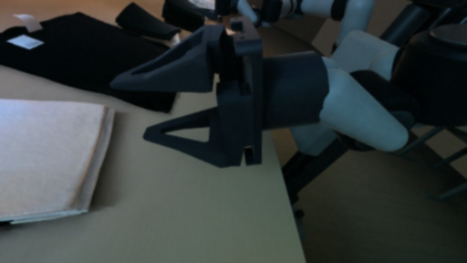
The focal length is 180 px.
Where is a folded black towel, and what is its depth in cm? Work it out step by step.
Pixel: (142, 22)
Endpoints: (121, 11), (170, 39)
Apparent span = sqrt((170 - 121)^2 + (39 - 11)^2) = 56 px
True span ≈ 16.7 cm
Depth = focal length * true span / apparent span = 180 * 16.7 / 56 = 53.7 cm
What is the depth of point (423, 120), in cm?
14.4
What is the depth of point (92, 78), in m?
0.33
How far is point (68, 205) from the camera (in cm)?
17.2
